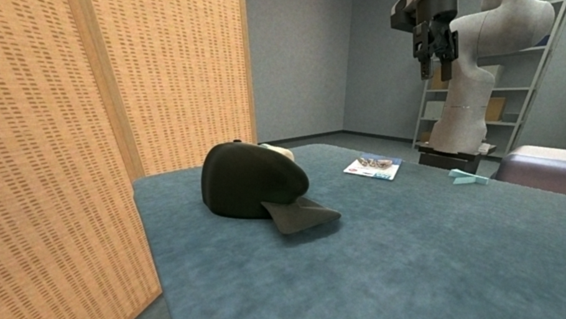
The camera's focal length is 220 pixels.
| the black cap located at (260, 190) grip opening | 12 cm |
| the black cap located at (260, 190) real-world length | 23 cm |
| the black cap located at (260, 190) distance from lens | 35 cm |
